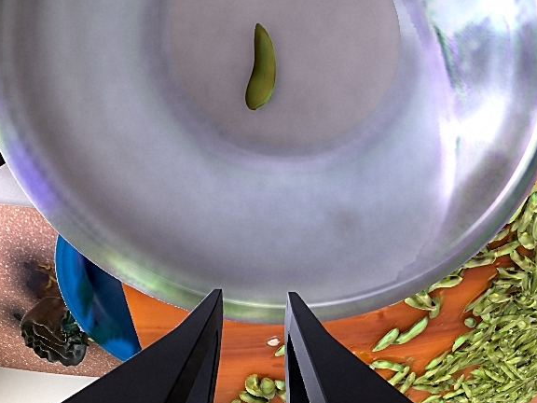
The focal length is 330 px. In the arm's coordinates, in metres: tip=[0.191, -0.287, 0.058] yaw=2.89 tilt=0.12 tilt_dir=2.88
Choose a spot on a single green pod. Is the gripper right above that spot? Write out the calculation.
Single green pod: at (261, 83)
Spot straight below the gripper: (243, 224)
Offset right in the picture: about 0.009 m
Offset up in the picture: about 0.067 m
Picture right, in the arm's axes = (cos(yaw), sin(yaw)) = (cos(2.89), sin(2.89)) = (-0.969, 0.249)
Picture up, in the arm's axes = (-sin(yaw), cos(yaw)) = (-0.249, -0.969)
Move = offset right * picture right + offset up * picture up = 0.009 * (-0.969, 0.249) + 0.067 * (-0.249, -0.969) = (-0.025, -0.063) m
New position = tip + move = (0.191, -0.287) + (-0.025, -0.063) = (0.166, -0.350) m
Length of the move = sqrt((-0.025)^2 + (-0.063)^2) = 0.068 m
Lined up (within 0.02 m)? 0.068 >= 0.02, so no
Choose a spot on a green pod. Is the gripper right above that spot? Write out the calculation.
Green pod: at (433, 374)
Spot straight below the gripper: (243, 224)
Offset right in the picture: about 0.218 m
Offset up in the picture: about -0.211 m
Picture right, in the arm's axes = (cos(yaw), sin(yaw)) = (cos(2.89), sin(2.89)) = (-0.969, 0.249)
Picture up, in the arm's axes = (-sin(yaw), cos(yaw)) = (-0.249, -0.969)
Move = offset right * picture right + offset up * picture up = 0.218 * (-0.969, 0.249) + (-0.211) * (-0.249, -0.969) = (-0.159, 0.259) m
New position = tip + move = (0.191, -0.287) + (-0.159, 0.259) = (0.032, -0.028) m
Length of the move = sqrt((-0.159)^2 + 0.259^2) = 0.304 m
Lined up (within 0.02 m)? 0.304 >= 0.02, so no
